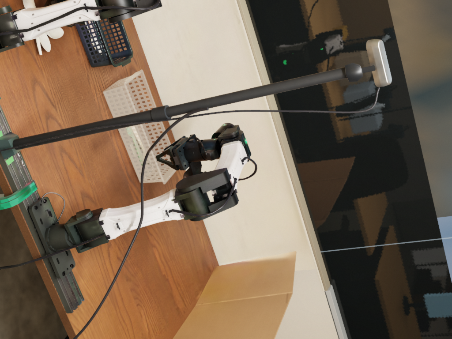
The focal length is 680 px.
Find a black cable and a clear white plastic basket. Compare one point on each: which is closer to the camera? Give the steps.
Black cable: at (75, 337), depth ≈ 156.5 cm
Clear white plastic basket: at (119, 103), depth ≈ 199.1 cm
Comparison: 156.5 < 199.1
Answer: black cable
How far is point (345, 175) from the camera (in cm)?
222.2
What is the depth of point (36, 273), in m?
2.698
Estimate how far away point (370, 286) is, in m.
2.366
